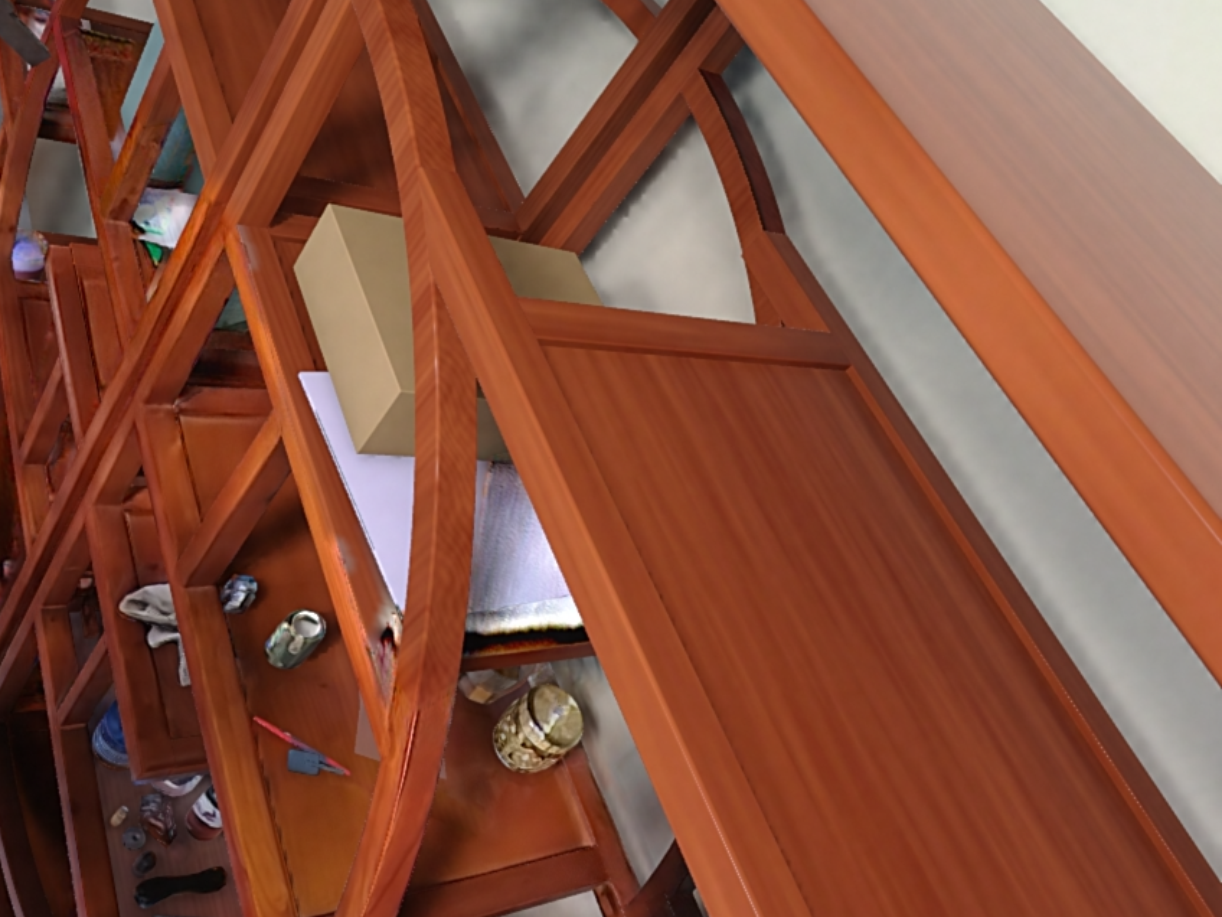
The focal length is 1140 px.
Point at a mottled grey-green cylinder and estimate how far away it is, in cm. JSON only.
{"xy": [307, 636], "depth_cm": 97.1}
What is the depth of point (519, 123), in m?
1.269
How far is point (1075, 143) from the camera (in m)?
0.545
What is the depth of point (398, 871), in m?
0.708
